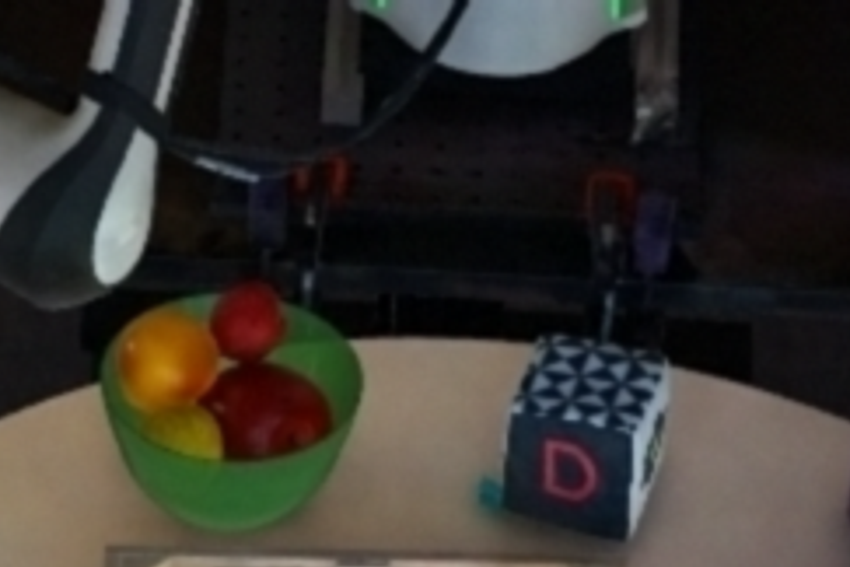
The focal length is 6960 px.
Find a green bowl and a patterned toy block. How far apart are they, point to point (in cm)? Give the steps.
Green bowl: at (190, 484), depth ~ 401.0 cm
Patterned toy block: at (571, 397), depth ~ 404.4 cm
Gap across the image ~ 22.7 cm
Depth gap = 404.4 - 401.0 = 3.4 cm
Distance = sqrt(gap across the image**2 + depth gap**2) = sqrt(22.7**2 + 3.4**2) = 23.0 cm
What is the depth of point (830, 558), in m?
4.075
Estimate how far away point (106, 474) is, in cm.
410.7
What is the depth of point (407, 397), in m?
4.170
